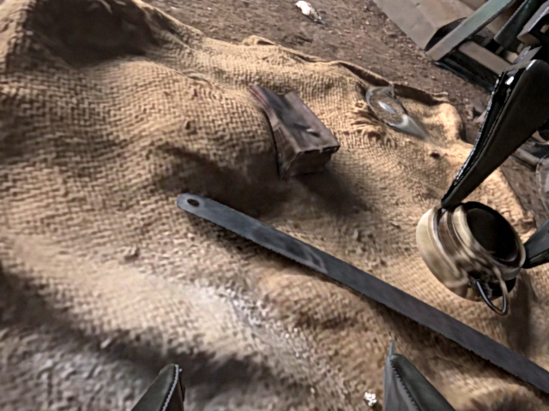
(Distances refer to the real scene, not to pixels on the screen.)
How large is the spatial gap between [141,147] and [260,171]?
0.090 m

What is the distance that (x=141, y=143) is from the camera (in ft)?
0.891

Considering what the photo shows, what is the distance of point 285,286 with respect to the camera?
24.3cm

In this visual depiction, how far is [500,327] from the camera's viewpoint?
0.284 metres

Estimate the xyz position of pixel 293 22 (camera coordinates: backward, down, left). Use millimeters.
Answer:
(-571, -284, -30)

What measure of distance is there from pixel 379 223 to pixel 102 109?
24.4cm

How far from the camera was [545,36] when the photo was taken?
5.93 inches

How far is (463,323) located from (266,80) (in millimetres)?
290

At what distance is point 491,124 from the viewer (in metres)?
0.189

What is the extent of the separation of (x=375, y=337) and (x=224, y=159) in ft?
0.535

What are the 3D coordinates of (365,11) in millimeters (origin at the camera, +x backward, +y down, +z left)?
(-735, -387, -182)

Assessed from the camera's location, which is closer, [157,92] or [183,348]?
[183,348]

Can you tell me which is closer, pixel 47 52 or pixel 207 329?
pixel 207 329

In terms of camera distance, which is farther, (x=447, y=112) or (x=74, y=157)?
(x=447, y=112)

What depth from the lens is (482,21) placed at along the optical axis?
0.647 metres

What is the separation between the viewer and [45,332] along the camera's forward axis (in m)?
0.193

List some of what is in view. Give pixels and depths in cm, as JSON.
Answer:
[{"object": "metal bearing sleeve", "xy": [469, 265], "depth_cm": 17.6}, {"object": "white crumpled paper", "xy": [306, 6], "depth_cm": 61.3}, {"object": "dark metal saw blade", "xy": [227, 218], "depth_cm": 26.2}]

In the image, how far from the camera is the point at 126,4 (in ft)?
1.102
